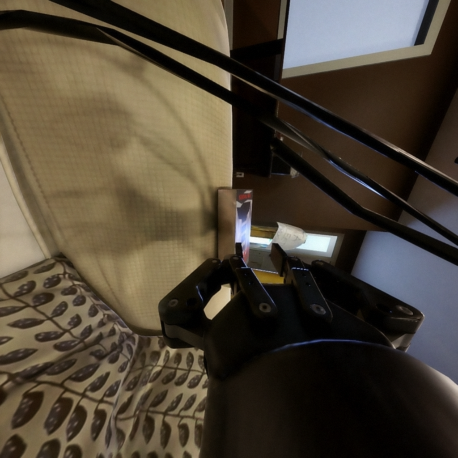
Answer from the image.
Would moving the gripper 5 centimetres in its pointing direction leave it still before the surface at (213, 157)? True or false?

True

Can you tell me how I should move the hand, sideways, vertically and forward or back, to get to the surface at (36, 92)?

Left 22.1 centimetres, up 16.3 centimetres, forward 0.9 centimetres

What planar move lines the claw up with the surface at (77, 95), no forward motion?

Left 18.2 centimetres, up 16.0 centimetres

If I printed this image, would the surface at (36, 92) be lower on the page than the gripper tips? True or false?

False

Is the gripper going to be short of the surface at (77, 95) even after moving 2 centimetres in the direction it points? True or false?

False

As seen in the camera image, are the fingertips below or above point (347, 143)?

Below

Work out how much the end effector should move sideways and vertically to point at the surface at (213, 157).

Left 5.7 centimetres, up 11.5 centimetres

